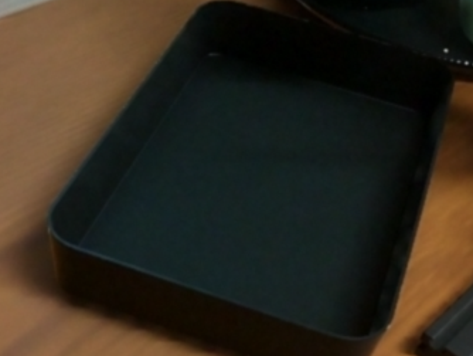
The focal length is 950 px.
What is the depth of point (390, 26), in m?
0.76
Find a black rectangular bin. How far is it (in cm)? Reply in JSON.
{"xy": [298, 200], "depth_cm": 58.8}
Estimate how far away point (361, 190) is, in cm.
60.2
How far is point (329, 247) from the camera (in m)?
0.56
